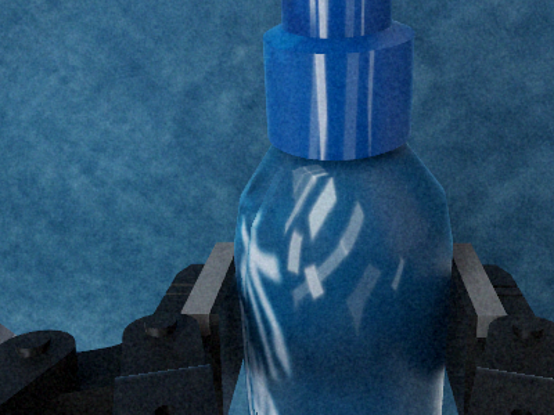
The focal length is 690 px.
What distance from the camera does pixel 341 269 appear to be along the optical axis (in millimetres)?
115

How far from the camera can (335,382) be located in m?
0.126

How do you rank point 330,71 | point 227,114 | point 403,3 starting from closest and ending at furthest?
1. point 330,71
2. point 403,3
3. point 227,114

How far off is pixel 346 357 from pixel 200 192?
0.381 feet

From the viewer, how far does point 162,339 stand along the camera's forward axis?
111mm

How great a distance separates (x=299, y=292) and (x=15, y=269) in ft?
0.531

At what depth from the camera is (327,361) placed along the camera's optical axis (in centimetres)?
12.4

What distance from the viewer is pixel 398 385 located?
12.8cm

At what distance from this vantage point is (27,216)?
0.239 meters

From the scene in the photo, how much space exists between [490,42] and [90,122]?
0.124m

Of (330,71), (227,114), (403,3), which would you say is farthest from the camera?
(227,114)

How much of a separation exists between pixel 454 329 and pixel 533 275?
4.56 inches

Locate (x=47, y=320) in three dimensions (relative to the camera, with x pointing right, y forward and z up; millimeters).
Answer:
(-83, 260, -40)

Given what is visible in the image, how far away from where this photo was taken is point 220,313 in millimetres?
122

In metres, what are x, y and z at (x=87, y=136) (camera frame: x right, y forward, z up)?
(-0.059, 0.222, 0.023)

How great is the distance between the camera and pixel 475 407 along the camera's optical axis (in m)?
0.082

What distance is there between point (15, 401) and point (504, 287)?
89 millimetres

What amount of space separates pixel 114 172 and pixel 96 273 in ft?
0.135

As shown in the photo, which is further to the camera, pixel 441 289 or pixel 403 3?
pixel 403 3

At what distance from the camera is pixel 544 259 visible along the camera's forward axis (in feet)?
0.749

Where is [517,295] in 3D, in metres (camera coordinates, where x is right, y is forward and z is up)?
(0.046, 0.132, -0.017)

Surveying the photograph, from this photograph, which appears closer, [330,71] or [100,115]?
[330,71]
